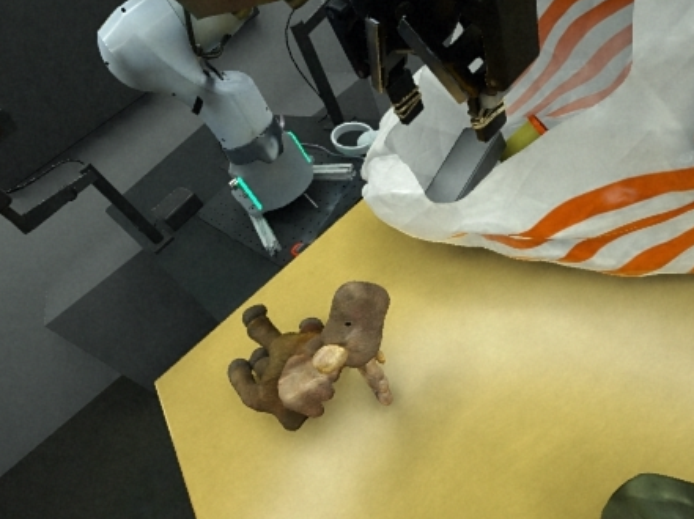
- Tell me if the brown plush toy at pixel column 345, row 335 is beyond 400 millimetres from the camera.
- No.
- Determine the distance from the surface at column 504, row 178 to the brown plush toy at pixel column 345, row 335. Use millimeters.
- 198 millimetres.
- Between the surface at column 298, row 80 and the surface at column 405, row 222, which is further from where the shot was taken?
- The surface at column 298, row 80.
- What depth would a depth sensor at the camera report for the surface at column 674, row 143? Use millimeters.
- 282 millimetres.
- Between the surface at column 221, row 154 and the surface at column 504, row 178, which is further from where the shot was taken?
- The surface at column 221, row 154.
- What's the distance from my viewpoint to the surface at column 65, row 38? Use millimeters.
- 1352 millimetres.
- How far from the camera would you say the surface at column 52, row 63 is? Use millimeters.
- 1354 millimetres.
